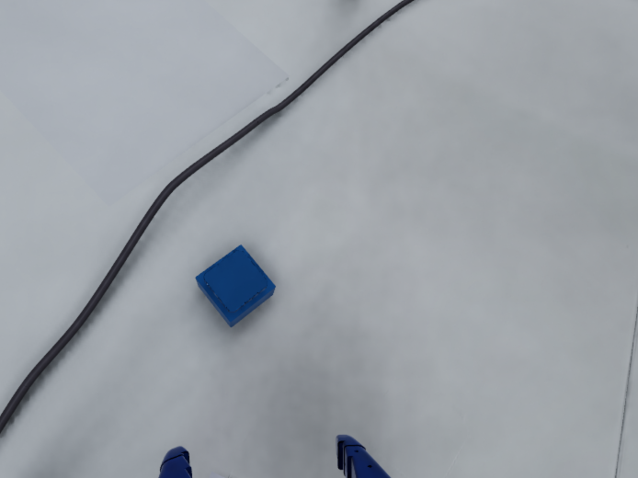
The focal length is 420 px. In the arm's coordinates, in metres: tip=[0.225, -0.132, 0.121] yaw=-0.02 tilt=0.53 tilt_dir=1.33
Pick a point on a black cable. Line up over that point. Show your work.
Black cable: pixel (181, 176)
Where the gripper would land: (288, 430)
Gap right in the picture ≈ -0.064 m
Gap up in the picture ≈ 0.133 m
Picture right, in the arm's axes = (cos(yaw), sin(yaw)) = (cos(-0.02), sin(-0.02)) = (1.000, -0.020)
Picture up, in the arm's axes = (-sin(yaw), cos(yaw)) = (0.020, 1.000)
Move = gap right × picture right + gap up × picture up = -0.064 × (1.000, -0.020) + 0.133 × (0.020, 1.000) = (-0.061, 0.134) m
Goal = tip + move = (0.225, -0.132) + (-0.061, 0.134) = (0.164, 0.002) m
Length of the move = √((-0.061)² + 0.134²) = 0.147 m
Already lined up (within 0.02 m)? 0.147 ≥ 0.02, so no
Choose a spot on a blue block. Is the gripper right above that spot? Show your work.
Blue block: pixel (242, 294)
Where the gripper would land: (288, 430)
Gap right in the picture ≈ -0.027 m
Gap up in the picture ≈ 0.069 m
Picture right, in the arm's axes = (cos(yaw), sin(yaw)) = (cos(-0.02), sin(-0.02)) = (1.000, -0.020)
Picture up, in the arm's axes = (-sin(yaw), cos(yaw)) = (0.020, 1.000)
Move = gap right × picture right + gap up × picture up = -0.027 × (1.000, -0.020) + 0.069 × (0.020, 1.000) = (-0.026, 0.070) m
Goal = tip + move = (0.225, -0.132) + (-0.026, 0.070) = (0.199, -0.062) m
Length of the move = √((-0.026)² + 0.070²) = 0.075 m
Lined up (within 0.02 m)? 0.075 ≥ 0.02, so no
